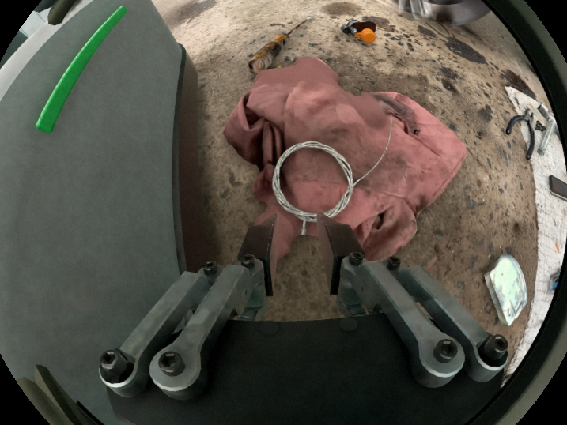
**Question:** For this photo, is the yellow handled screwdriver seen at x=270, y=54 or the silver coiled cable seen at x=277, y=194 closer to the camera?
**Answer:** silver coiled cable

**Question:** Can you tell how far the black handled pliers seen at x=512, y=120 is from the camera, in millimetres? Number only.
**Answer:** 205

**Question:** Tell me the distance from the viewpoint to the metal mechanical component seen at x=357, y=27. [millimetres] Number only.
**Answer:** 290

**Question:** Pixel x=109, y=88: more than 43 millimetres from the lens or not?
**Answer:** yes

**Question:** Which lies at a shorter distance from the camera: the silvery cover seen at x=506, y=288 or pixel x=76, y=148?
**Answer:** pixel x=76, y=148

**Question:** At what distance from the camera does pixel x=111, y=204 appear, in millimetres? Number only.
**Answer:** 94

